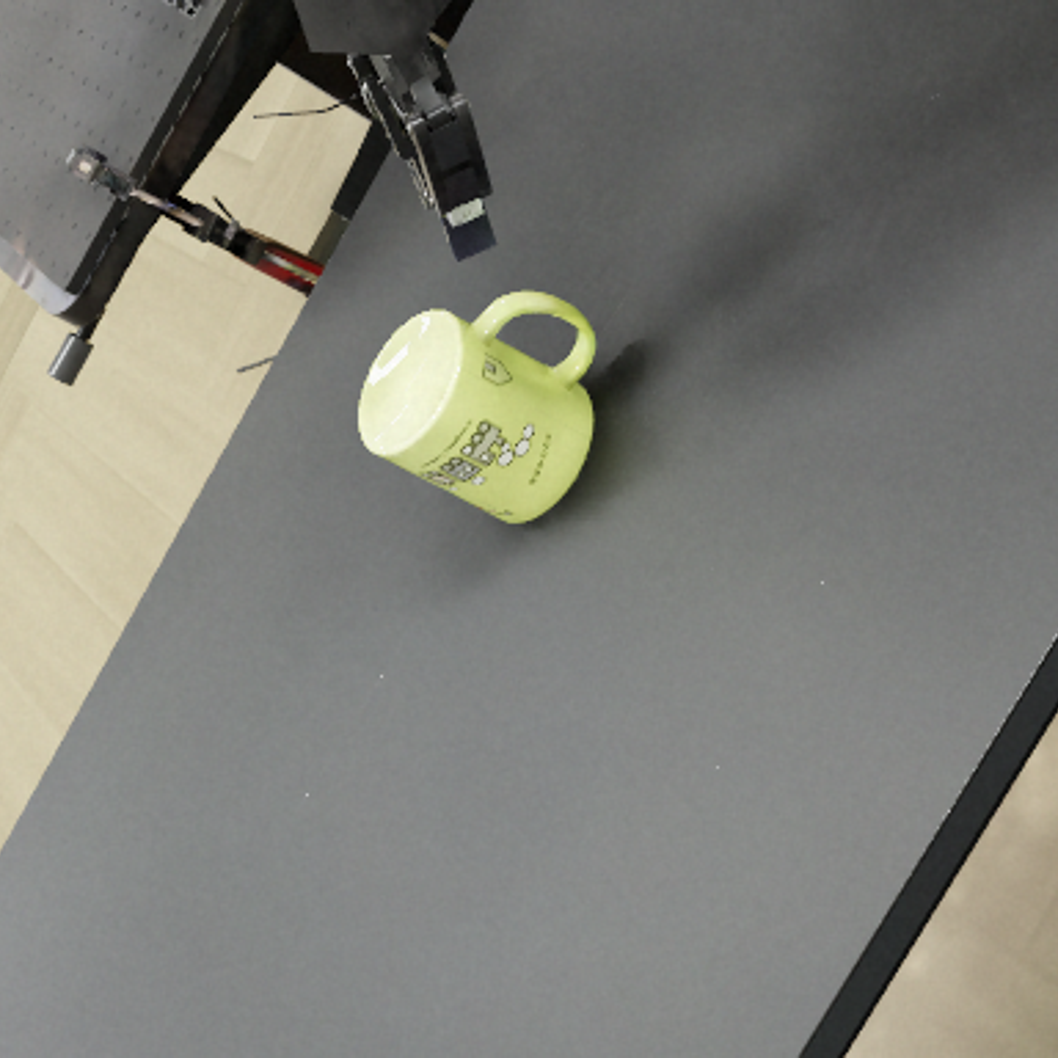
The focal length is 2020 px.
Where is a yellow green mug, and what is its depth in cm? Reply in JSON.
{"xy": [513, 433], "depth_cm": 105.0}
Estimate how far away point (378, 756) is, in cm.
112.3
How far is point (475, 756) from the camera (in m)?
1.06
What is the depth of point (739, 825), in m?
0.90
